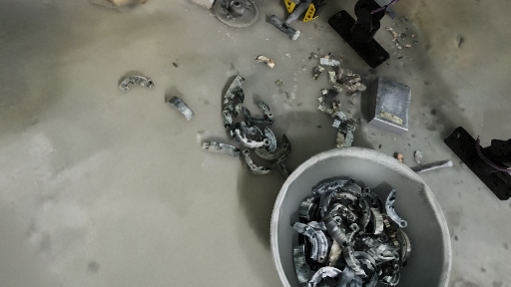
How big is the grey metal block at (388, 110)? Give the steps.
Actual size ~ 13.6 cm
Edges: (387, 130), (392, 80)
Size in the image = sqrt((392 - 387)**2 + (130 - 80)**2) = 50 px
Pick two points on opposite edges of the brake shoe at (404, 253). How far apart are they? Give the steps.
Actual size ~ 7.0 cm
Edges: (404, 231), (404, 266)
Size in the image = 266 - 231 = 35 px
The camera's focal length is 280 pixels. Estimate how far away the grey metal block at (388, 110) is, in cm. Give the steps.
Depth = focal length * actual size / size in the image = 280 * 13.6 / 50 = 76.2 cm
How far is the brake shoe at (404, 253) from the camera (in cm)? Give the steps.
Depth = focal length * actual size / size in the image = 280 * 7.0 / 35 = 56.0 cm
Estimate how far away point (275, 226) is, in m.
0.505
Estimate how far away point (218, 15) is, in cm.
75.9
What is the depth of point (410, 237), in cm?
58.8
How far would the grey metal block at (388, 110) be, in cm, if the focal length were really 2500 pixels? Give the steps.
Depth = focal length * actual size / size in the image = 2500 * 13.6 / 50 = 680.0 cm
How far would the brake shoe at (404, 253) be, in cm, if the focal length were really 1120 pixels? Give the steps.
Depth = focal length * actual size / size in the image = 1120 * 7.0 / 35 = 224.0 cm
